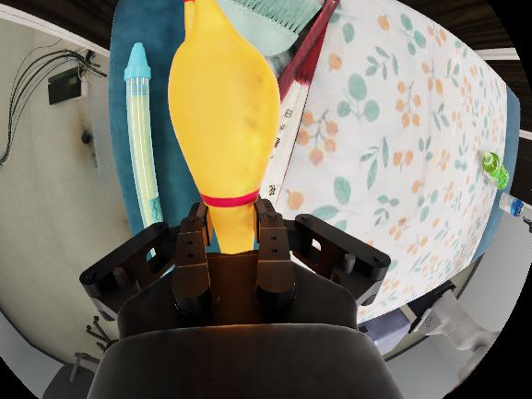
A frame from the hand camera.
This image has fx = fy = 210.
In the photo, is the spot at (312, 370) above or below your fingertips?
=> Below
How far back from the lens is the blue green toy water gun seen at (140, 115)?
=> Approximately 19.8 centimetres
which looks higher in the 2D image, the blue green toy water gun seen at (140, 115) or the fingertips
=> The blue green toy water gun seen at (140, 115)
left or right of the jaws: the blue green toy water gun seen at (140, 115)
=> Left
